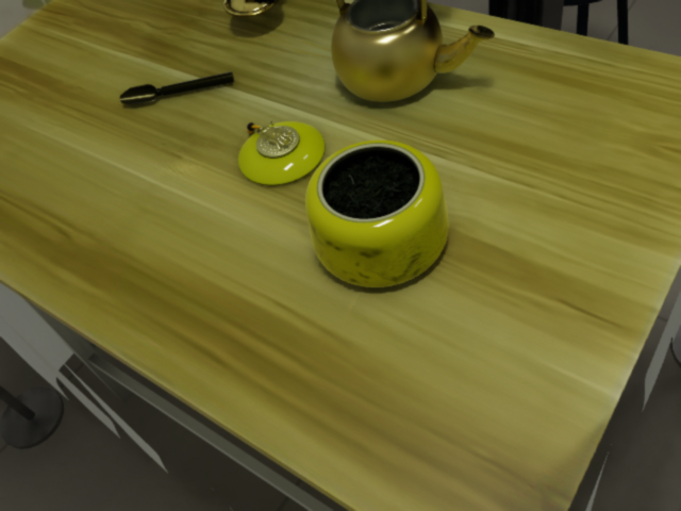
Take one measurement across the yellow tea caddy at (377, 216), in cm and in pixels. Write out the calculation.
Actual span: about 13.7 cm
Edge pixels: (362, 141), (391, 286)
Span in the image = sqrt((391 - 362)^2 + (286 - 141)^2) = 148 px
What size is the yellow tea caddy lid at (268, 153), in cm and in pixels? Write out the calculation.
Actual span: about 9.7 cm
Edge pixels: (239, 153), (324, 153)
Span in the image = 324 - 239 = 85 px
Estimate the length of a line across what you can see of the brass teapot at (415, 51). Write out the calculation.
Actual span: about 15.8 cm
Edge pixels: (331, 51), (473, 51)
Span in the image = 473 - 331 = 142 px
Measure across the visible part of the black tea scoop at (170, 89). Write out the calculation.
Actual span: about 14.8 cm
Edge pixels: (120, 97), (234, 80)
Span in the image = sqrt((234 - 120)^2 + (97 - 80)^2) = 115 px
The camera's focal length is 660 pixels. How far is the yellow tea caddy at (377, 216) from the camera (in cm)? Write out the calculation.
Distance from the camera = focal length * actual span / span in the image = 660 * 13.7 / 148 = 61.1 cm
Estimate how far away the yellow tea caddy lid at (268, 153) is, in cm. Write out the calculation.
Distance from the camera = focal length * actual span / span in the image = 660 * 9.7 / 85 = 75.3 cm
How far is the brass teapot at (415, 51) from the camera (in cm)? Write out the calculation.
Distance from the camera = focal length * actual span / span in the image = 660 * 15.8 / 142 = 73.4 cm
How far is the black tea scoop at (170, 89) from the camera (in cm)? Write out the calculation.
Distance from the camera = focal length * actual span / span in the image = 660 * 14.8 / 115 = 84.9 cm
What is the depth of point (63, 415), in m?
1.457
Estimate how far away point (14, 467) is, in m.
1.400
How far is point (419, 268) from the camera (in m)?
0.601
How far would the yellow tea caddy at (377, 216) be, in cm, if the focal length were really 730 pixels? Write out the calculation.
Distance from the camera = focal length * actual span / span in the image = 730 * 13.7 / 148 = 67.6 cm
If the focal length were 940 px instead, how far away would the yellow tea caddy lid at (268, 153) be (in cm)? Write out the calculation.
Distance from the camera = focal length * actual span / span in the image = 940 * 9.7 / 85 = 107.3 cm
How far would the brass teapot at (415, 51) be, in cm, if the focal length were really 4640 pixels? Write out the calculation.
Distance from the camera = focal length * actual span / span in the image = 4640 * 15.8 / 142 = 516.3 cm
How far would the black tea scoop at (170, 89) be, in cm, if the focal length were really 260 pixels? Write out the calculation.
Distance from the camera = focal length * actual span / span in the image = 260 * 14.8 / 115 = 33.5 cm
